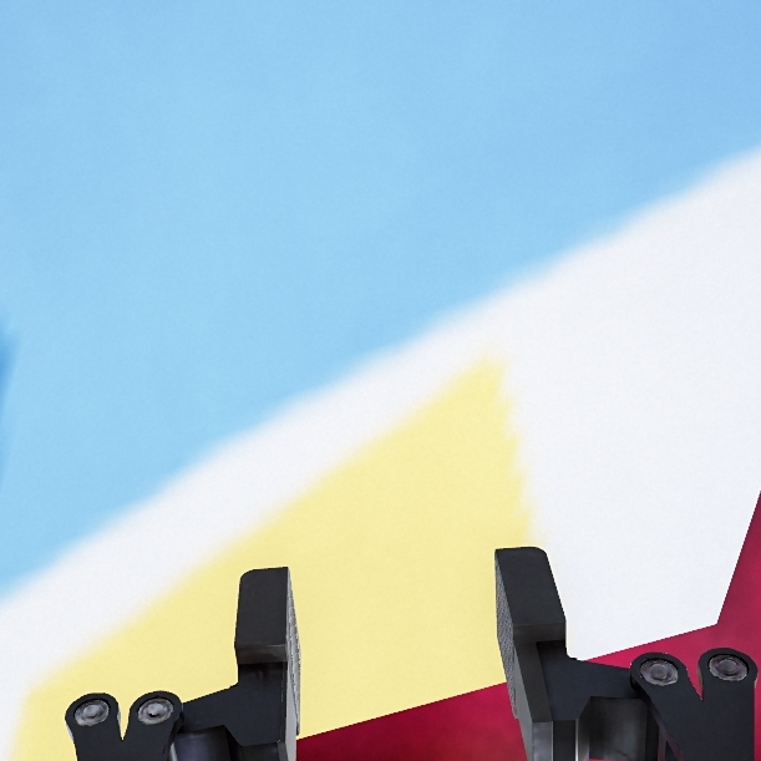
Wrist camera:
Checking: how far is the spot at pixel (455, 490) from my camera right now? Use mm. Reply in plain English.
The spot at pixel (455, 490) appears at a camera distance of 225 mm.

For the fingers to point straight at the spot at pixel (603, 355), how much horizontal and vertical travel is needed? Use mm. Reply in plain English.
For a straight-on approach to the spot at pixel (603, 355), shift the end effector 43 mm to the right and 17 mm up.

Is the spot at pixel (455, 490) leftward or rightward of the gripper? Reply in plain English.
With the gripper as reference, the spot at pixel (455, 490) sits to the right.

